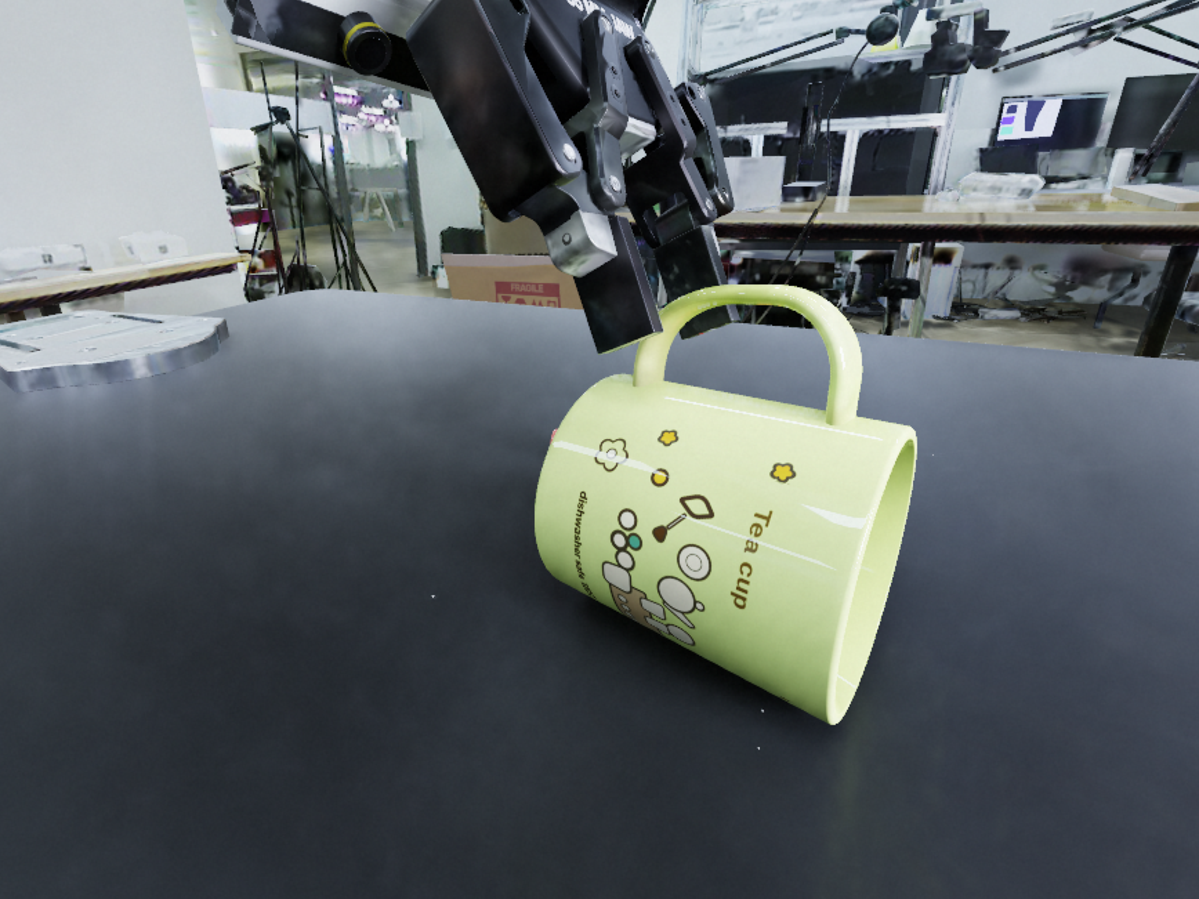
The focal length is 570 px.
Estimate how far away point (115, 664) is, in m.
0.196
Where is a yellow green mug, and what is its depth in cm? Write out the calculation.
Position in the image: (736, 507)
Endpoints: (666, 637), (839, 311)
Size in the image = sqrt((839 - 666)^2 + (637 - 311)^2) = 369 px
True size ≈ 10.5 cm
Depth = focal length * true size / size in the image = 570 * 10.5 / 369 = 16.2 cm
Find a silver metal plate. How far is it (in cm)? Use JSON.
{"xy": [119, 337], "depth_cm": 54.6}
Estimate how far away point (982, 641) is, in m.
0.194
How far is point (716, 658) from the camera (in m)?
0.163
